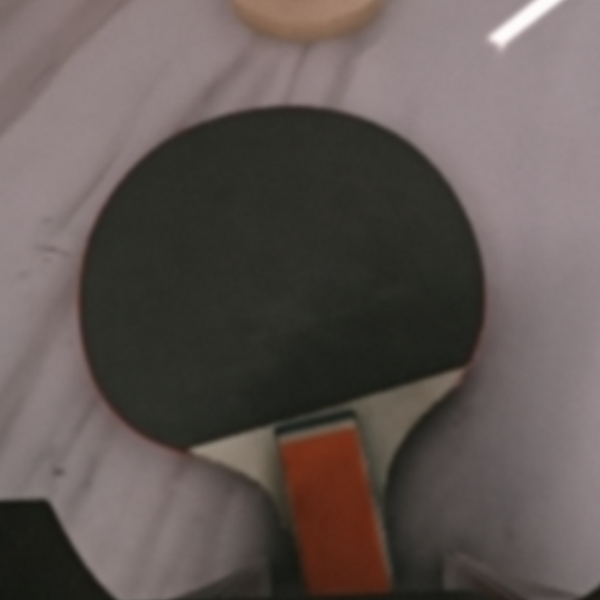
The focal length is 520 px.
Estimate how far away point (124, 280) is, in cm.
19.1
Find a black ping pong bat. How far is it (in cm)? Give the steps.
Pixel: (311, 293)
Edge pixels: (80, 270), (448, 394)
Apparent size = √((448 - 80)² + (394 - 270)²) = 388 px
True size ≈ 13.9 cm
Distance from the camera = focal length · true size / apparent size = 520 · 13.9 / 388 = 18.6 cm
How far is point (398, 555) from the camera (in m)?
0.15
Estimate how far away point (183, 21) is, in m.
0.29
